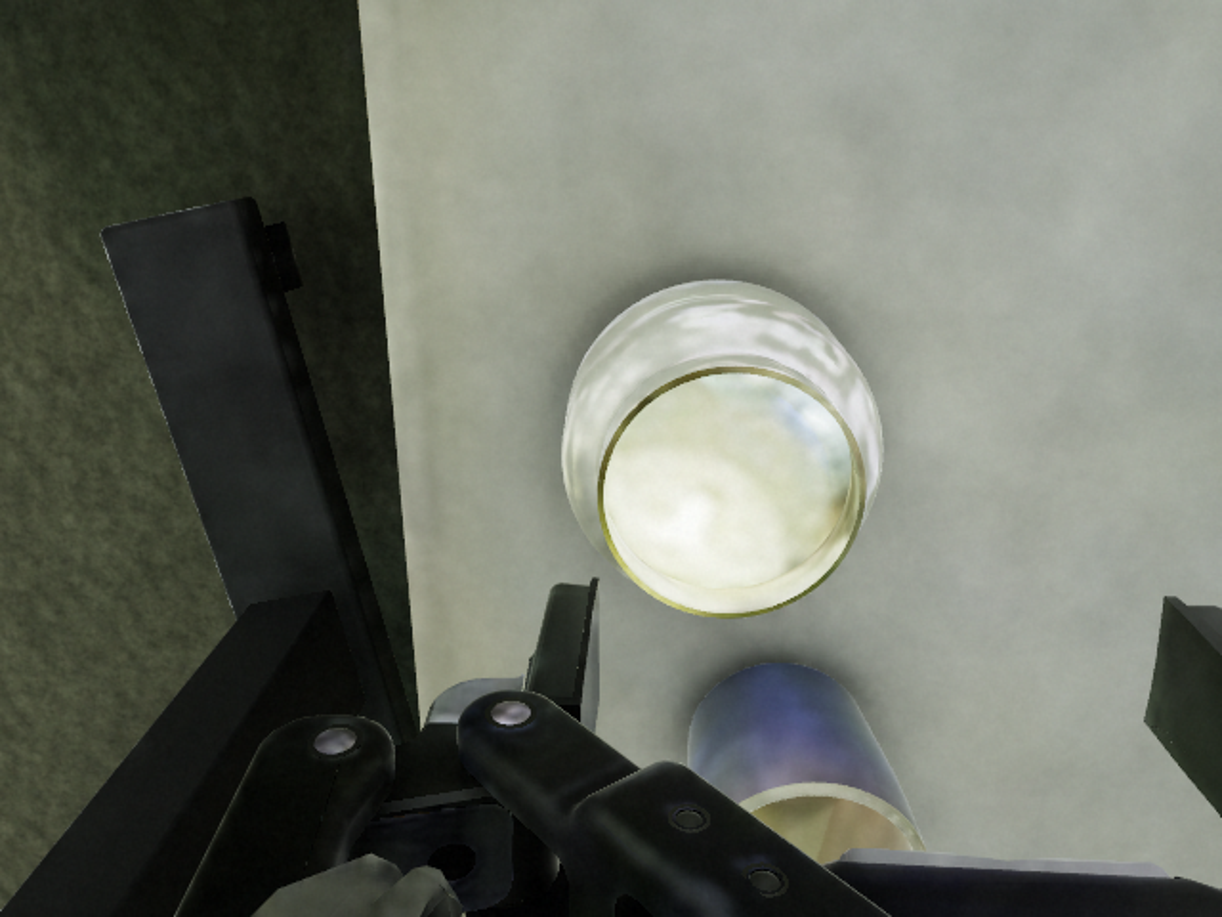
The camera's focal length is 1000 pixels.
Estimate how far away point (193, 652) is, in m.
0.814
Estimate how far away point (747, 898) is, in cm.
7.9
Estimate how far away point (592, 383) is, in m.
0.236
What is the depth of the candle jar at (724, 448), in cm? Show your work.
True size ≈ 7.7 cm
Edge pixels: (584, 355), (855, 536)
Apparent size = √((855 - 584)² + (536 - 355)²) = 326 px
Depth = focal length · true size / apparent size = 1000 · 7.7 / 326 = 23.6 cm
